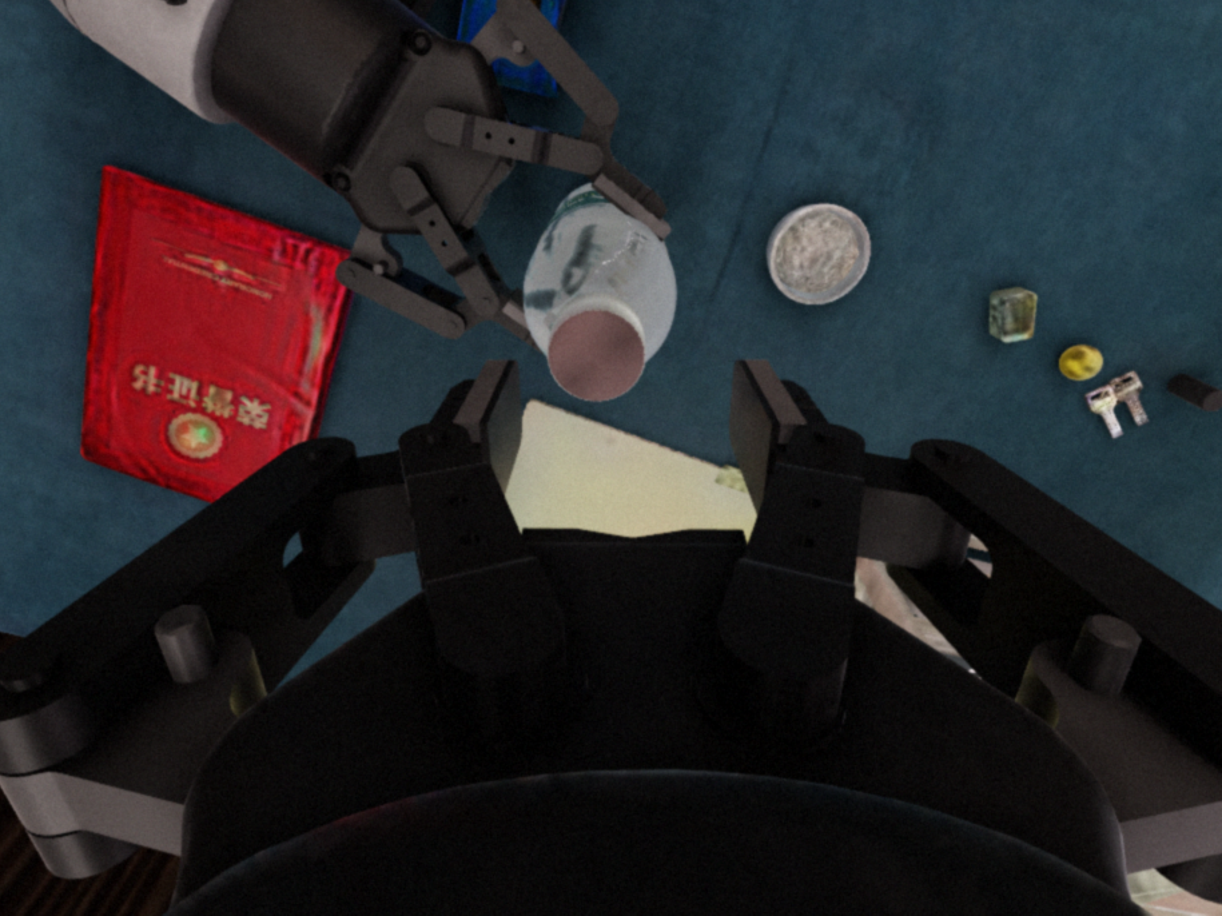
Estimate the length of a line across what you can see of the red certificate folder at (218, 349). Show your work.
True size: about 15.8 cm
Edge pixels: (89, 316), (332, 378)
Size in pixels = sqrt((332 - 89)^2 + (378 - 316)^2) = 251 px
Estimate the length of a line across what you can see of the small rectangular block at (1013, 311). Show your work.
True size: about 3.4 cm
Edge pixels: (1013, 287), (1013, 341)
Size in pixels = 341 - 287 = 54 px
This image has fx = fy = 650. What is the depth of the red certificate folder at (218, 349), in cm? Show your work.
Depth = focal length * true size / size in pixels = 650 * 15.8 / 251 = 40.9 cm
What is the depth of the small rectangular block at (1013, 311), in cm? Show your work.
Depth = focal length * true size / size in pixels = 650 * 3.4 / 54 = 40.9 cm
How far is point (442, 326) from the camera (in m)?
0.287
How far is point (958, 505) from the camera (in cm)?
9.6
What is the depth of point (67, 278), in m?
0.421
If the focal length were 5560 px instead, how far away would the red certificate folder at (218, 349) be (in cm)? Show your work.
Depth = focal length * true size / size in pixels = 5560 * 15.8 / 251 = 350.0 cm
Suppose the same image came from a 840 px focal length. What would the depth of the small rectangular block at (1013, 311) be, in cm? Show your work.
Depth = focal length * true size / size in pixels = 840 * 3.4 / 54 = 52.9 cm
